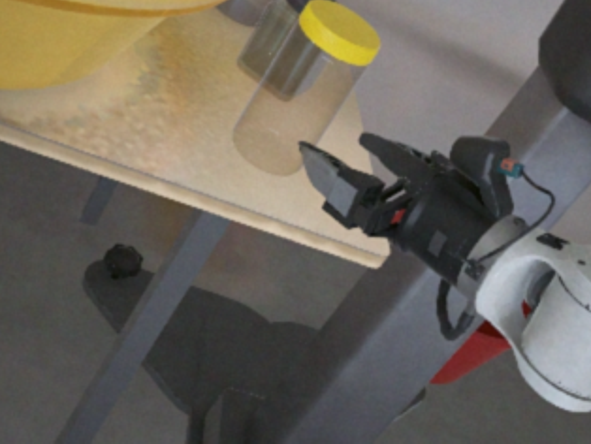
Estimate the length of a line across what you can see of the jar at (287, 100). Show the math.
True size: about 7.3 cm
Endpoints: (259, 82), (329, 127)
Size in the image = sqrt((329 - 259)^2 + (127 - 82)^2) = 83 px
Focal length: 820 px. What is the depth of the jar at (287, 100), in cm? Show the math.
Depth = focal length * true size / size in the image = 820 * 7.3 / 83 = 72.1 cm
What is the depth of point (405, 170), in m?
0.723
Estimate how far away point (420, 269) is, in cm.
94.6
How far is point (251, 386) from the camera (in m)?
1.393
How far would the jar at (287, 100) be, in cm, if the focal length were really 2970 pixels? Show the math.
Depth = focal length * true size / size in the image = 2970 * 7.3 / 83 = 261.2 cm
